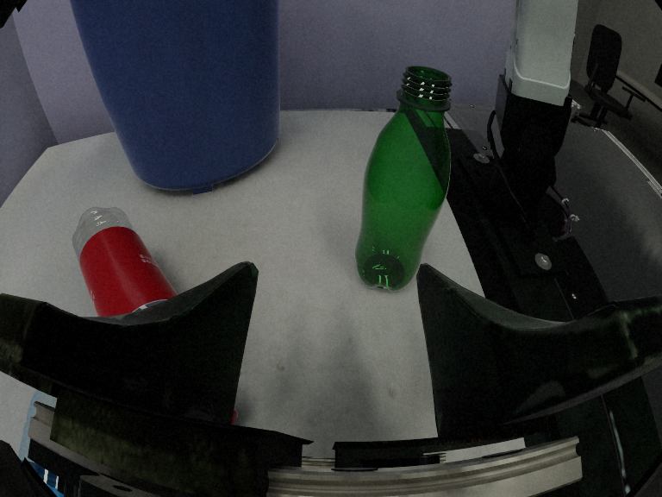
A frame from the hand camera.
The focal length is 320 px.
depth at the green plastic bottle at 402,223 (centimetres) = 19.1
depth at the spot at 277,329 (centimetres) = 23.7
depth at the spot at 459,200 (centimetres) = 35.8
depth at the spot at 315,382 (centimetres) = 21.0
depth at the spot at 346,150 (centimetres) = 39.6
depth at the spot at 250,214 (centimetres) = 31.7
